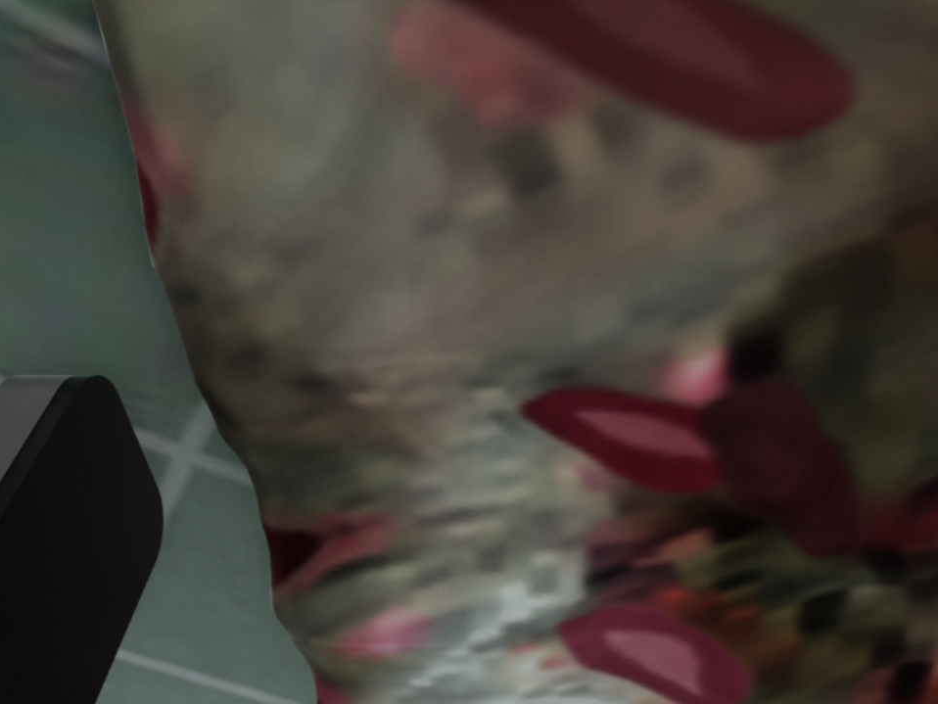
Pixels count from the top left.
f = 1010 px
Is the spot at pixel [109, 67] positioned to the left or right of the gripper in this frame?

Left

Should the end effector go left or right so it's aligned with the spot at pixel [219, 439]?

Left

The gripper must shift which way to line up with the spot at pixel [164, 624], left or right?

Left

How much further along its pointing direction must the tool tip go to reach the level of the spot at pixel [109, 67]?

~17 mm

